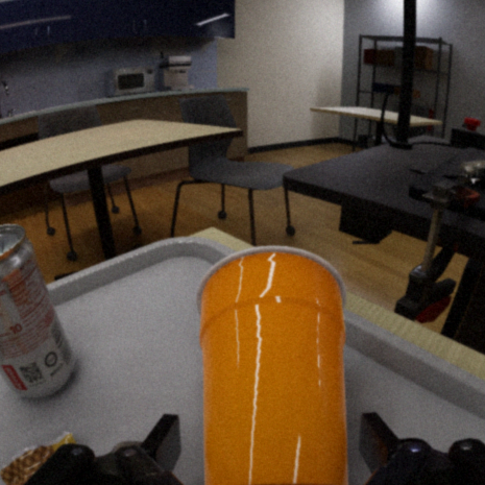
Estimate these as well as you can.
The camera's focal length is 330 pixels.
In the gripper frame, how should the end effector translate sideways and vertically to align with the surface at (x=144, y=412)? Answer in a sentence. To line the gripper up with the surface at (x=144, y=412) in its own frame, it should move 3.0 inches to the left and 0.4 inches down.
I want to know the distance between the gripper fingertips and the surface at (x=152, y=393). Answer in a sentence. The surface at (x=152, y=393) lies roughly 3.4 inches from the fingertips.
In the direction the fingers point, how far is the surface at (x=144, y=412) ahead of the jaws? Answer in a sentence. The surface at (x=144, y=412) lies ahead of the gripper tips, along the gripper axis, by 1.2 inches.
